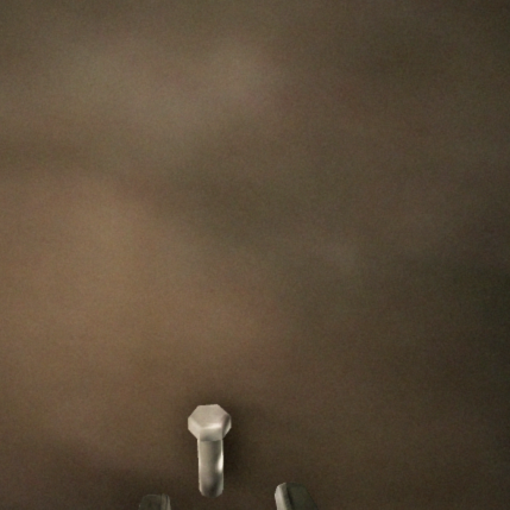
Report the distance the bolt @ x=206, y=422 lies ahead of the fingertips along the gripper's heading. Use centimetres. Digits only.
1.2
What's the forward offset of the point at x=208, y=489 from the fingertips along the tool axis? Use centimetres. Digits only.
0.9
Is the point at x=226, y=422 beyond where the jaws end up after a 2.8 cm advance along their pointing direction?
No
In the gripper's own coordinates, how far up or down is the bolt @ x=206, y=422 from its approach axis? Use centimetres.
1.1 up
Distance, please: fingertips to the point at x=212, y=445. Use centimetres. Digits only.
1.2
